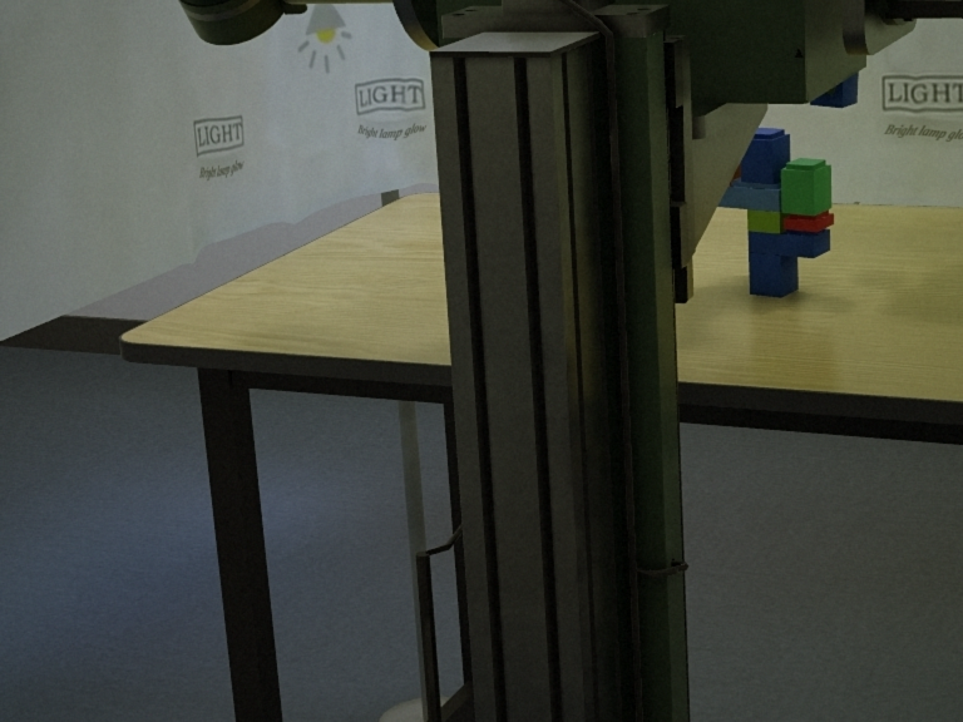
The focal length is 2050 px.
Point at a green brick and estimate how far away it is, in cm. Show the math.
Pixel: (804, 189)
Edge pixels: (806, 157), (806, 215)
Size in pixels = 215 − 157 = 58 px
Physical size ≈ 5.1 cm
Depth = focal length × physical size ÷ size in pixels = 2050 × 5.1 ÷ 58 = 180.3 cm
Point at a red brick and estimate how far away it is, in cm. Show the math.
Pixel: (796, 219)
Edge pixels: (783, 225), (833, 219)
Size in pixels = √((833 − 783)² + (225 − 219)²) = 50 px
Physical size ≈ 4.4 cm
Depth = focal length × physical size ÷ size in pixels = 2050 × 4.4 ÷ 50 = 180.4 cm
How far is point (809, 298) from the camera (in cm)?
179.7
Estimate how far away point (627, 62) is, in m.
1.277
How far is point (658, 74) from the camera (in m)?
1.293
